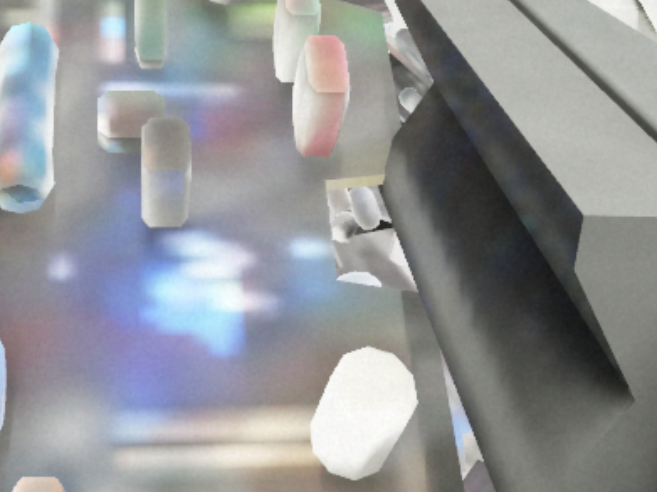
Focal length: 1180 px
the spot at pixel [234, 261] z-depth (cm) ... 10.4
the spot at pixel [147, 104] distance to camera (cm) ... 11.0
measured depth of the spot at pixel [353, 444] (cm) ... 8.9
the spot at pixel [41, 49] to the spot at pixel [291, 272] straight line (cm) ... 3.1
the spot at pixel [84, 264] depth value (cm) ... 10.2
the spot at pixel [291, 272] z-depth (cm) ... 10.5
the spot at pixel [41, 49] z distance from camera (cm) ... 10.8
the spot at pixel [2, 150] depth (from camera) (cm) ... 10.1
